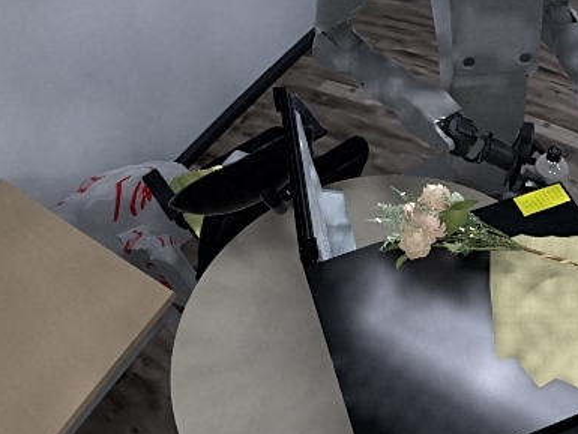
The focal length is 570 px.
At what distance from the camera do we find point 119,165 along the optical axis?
2.587m

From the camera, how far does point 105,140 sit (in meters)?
2.473

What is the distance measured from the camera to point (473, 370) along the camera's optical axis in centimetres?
65.8

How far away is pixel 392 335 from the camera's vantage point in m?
0.715

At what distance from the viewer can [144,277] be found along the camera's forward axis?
61.38 inches

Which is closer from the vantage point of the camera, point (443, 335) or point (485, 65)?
point (443, 335)

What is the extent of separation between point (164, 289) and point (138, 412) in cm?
83.1

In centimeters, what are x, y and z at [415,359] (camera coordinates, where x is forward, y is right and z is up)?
(68.7, 15.8, -17.6)

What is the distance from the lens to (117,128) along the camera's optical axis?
8.213 feet

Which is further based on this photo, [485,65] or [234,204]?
[234,204]

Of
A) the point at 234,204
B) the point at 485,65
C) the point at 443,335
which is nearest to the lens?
the point at 443,335

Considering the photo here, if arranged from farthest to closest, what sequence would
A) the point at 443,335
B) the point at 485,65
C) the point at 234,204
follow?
the point at 234,204 → the point at 485,65 → the point at 443,335

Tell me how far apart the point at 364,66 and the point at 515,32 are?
1.229 ft

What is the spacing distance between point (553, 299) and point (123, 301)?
116.8cm

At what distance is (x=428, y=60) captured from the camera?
2966 mm

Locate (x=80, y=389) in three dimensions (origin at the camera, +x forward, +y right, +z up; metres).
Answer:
(1.378, -0.548, -0.440)

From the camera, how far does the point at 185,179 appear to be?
2051 millimetres

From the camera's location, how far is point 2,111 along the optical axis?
79.34 inches

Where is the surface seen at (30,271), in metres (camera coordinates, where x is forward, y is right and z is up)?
(1.703, -0.827, -0.156)

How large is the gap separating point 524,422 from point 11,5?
2.106m

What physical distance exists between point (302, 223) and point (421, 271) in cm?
20.3

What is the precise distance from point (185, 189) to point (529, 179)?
2.491 ft
